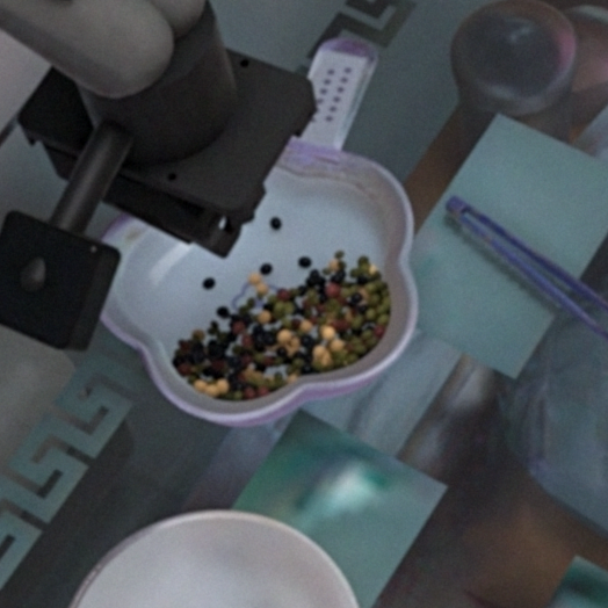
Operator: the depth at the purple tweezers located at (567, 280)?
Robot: 78.2 centimetres
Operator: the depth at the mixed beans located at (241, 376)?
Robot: 77.4 centimetres
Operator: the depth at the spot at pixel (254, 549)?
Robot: 70.6 centimetres
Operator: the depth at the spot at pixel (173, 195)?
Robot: 67.1 centimetres
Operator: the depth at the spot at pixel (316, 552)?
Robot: 68.0 centimetres
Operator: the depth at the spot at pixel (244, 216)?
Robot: 65.3 centimetres
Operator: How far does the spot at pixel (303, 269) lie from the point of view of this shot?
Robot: 80.7 centimetres
